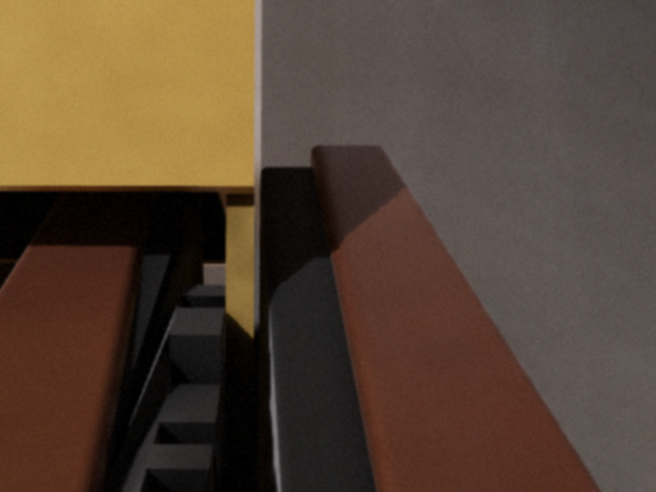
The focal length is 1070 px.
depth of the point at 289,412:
1.5 inches
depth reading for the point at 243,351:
1.8 inches
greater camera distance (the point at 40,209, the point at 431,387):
the point at 40,209
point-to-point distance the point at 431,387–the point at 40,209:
2.0 inches
